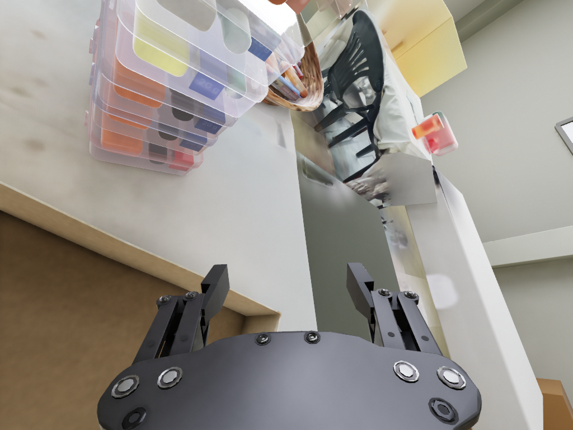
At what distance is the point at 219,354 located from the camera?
0.218ft

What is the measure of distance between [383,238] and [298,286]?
0.547 meters

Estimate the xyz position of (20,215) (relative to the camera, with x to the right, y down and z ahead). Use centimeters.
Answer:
(-20.7, 0.1, 18.3)

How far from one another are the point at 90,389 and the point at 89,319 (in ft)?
0.171

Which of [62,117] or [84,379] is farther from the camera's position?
[62,117]

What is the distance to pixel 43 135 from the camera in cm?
21.8

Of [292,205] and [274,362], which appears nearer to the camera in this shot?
[274,362]

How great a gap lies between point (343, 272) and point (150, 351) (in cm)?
55.9

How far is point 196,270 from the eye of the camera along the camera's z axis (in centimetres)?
27.5

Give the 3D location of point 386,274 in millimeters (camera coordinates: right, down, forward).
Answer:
(319, 190, 750)

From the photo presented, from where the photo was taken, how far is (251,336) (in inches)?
2.86

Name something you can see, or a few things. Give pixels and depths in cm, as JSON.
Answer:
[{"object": "packed clear tub", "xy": [158, 54], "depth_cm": 15.3}, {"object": "toothpaste carton", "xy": [290, 94], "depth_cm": 50.2}]

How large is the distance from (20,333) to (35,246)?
2.54 inches

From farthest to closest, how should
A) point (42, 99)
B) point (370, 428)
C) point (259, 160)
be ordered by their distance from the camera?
1. point (259, 160)
2. point (42, 99)
3. point (370, 428)

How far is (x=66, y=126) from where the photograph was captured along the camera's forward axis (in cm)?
23.3

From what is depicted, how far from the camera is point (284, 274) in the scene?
367mm

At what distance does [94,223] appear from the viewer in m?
0.223

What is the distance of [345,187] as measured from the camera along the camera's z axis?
29.49 inches
